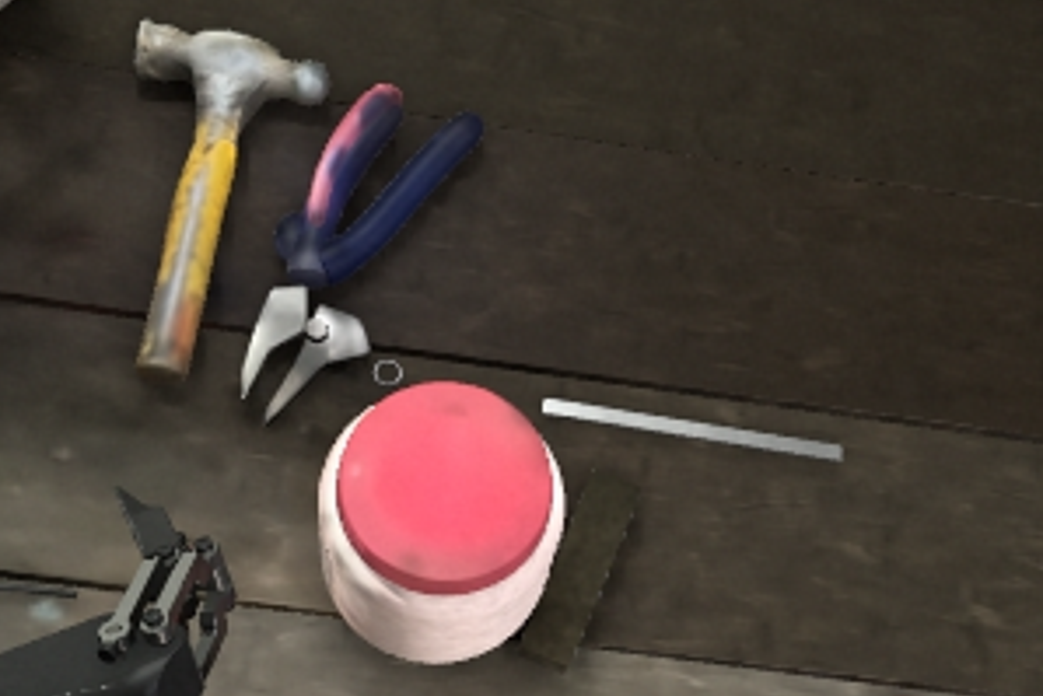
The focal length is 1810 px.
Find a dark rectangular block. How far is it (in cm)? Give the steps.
Location: (547, 624)
Edge pixels: (540, 664), (616, 479)
Size in pixels = sqrt((616 - 540)^2 + (664 - 479)^2) = 200 px
True size ≈ 10.6 cm
Depth = focal length * true size / size in pixels = 1810 * 10.6 / 200 = 95.9 cm
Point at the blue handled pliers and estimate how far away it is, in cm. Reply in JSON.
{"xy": [404, 194], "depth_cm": 98.3}
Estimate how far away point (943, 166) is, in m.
1.058
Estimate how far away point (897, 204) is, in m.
1.044
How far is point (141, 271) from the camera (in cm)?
96.9
